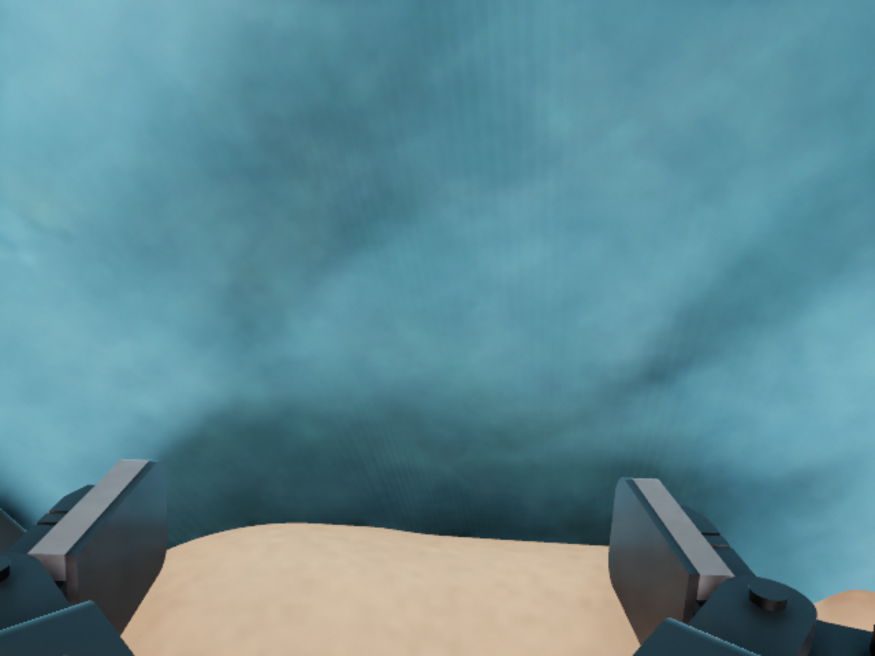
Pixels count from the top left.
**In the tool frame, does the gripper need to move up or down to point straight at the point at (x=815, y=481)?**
Down

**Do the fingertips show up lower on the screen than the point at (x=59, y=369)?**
Yes

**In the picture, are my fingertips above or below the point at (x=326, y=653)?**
Above

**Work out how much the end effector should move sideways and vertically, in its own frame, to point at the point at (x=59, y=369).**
Left: 7.7 cm / up: 2.0 cm

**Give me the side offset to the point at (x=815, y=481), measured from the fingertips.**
Right: 11.0 cm

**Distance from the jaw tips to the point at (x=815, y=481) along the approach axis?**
4.1 cm

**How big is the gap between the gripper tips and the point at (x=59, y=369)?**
8.5 cm

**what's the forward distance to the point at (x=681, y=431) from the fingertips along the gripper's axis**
3.5 cm

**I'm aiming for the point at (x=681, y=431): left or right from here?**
Right

